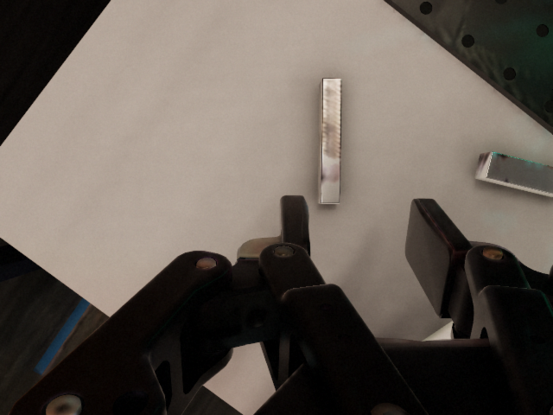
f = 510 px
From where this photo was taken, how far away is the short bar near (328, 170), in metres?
Close to 0.236 metres.

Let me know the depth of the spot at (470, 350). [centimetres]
Looks like 9.5 centimetres.

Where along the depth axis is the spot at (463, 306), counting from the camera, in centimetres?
Around 12.9 centimetres.

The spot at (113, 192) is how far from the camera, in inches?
Estimated at 9.6 inches.

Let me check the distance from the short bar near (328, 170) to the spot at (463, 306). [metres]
About 0.117 metres.

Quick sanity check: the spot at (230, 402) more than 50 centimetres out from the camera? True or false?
False.

